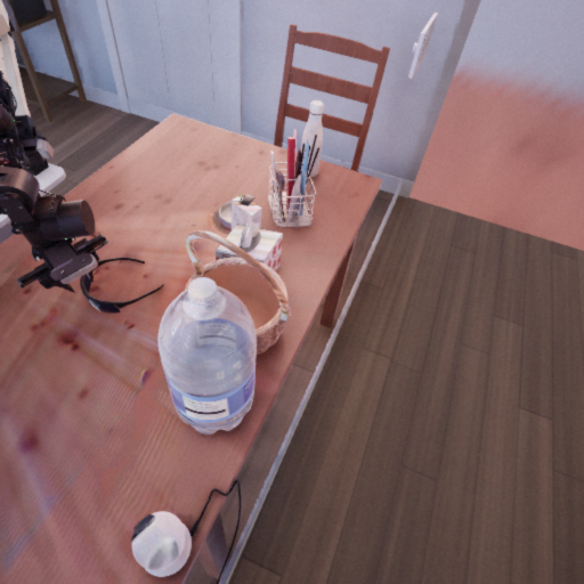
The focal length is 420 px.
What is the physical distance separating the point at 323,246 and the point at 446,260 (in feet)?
4.271

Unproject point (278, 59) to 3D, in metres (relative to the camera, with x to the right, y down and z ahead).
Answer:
(-0.069, -1.229, 2.239)

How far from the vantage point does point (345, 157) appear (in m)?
2.498

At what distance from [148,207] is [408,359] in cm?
120.6

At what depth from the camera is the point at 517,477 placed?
151.1 centimetres

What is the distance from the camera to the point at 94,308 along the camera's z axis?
0.929 meters

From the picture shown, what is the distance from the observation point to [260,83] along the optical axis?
7.784 feet

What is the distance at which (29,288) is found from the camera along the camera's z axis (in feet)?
3.114

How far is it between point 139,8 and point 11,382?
91.02 inches

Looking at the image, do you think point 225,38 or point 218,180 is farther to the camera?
point 225,38

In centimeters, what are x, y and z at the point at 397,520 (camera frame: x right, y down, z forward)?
(34.6, 75.0, 138.8)

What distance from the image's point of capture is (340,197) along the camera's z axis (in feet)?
4.113

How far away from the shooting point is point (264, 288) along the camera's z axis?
3.109 ft

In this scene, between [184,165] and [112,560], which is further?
[184,165]

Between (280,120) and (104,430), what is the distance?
1532 millimetres

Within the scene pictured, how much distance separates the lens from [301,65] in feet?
7.266

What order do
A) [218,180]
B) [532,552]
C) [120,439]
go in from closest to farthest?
[120,439] < [218,180] < [532,552]
